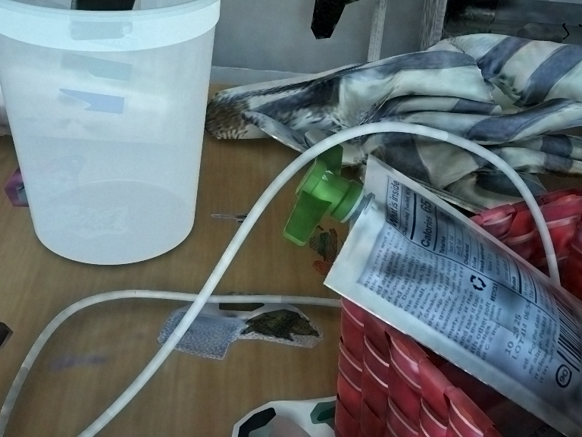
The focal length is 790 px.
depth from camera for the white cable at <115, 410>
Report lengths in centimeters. 27.7
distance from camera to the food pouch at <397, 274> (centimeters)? 25.4
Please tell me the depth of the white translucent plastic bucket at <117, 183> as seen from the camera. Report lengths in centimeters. 37.8
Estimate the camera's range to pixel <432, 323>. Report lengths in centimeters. 25.0
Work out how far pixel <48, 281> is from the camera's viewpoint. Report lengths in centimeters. 39.5
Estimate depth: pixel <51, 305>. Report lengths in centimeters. 38.0
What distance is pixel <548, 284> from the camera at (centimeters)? 30.1
